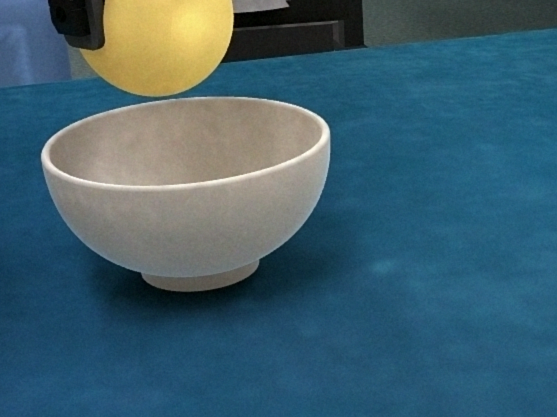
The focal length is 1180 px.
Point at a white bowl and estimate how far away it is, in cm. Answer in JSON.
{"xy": [240, 164], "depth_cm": 54.5}
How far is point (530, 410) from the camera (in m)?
0.40
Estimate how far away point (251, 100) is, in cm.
53.8
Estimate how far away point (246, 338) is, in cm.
45.2
